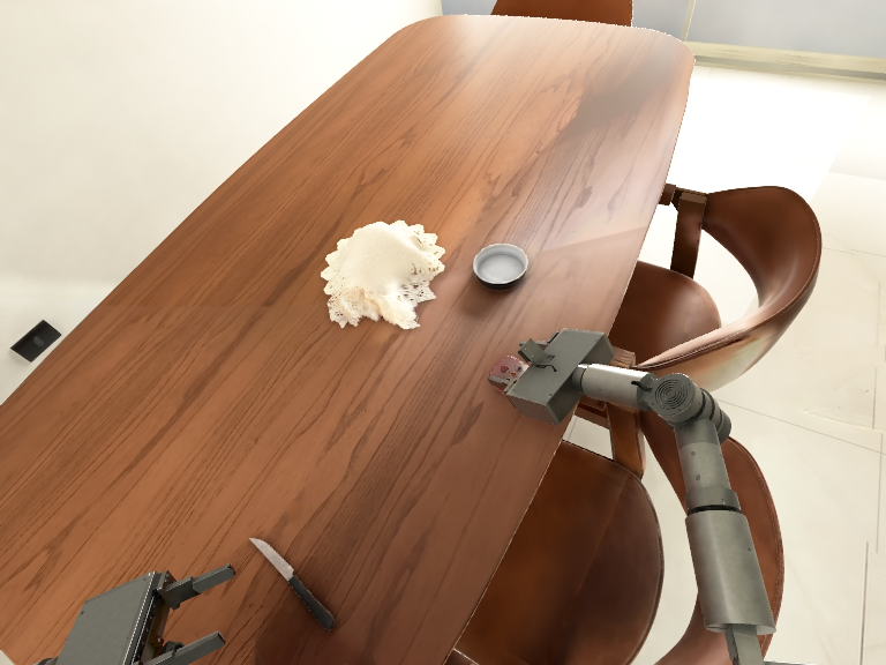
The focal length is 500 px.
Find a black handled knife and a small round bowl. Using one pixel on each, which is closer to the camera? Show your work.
Black handled knife: pixel (317, 609), depth ≈ 70.3 cm
Small round bowl: pixel (503, 275), depth ≈ 102.3 cm
Compare the depths: 70.3 < 102.3
Answer: black handled knife
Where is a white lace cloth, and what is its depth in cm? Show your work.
Position in the image: (398, 263)
Edges: (320, 273), (436, 275)
Size in the image = sqrt((436 - 320)^2 + (275 - 273)^2) = 116 px
Physical size ≈ 25.9 cm
Depth = focal length * physical size / size in the image = 500 * 25.9 / 116 = 111.6 cm
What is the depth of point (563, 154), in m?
1.230
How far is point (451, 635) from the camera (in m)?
0.670
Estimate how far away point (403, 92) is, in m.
1.499
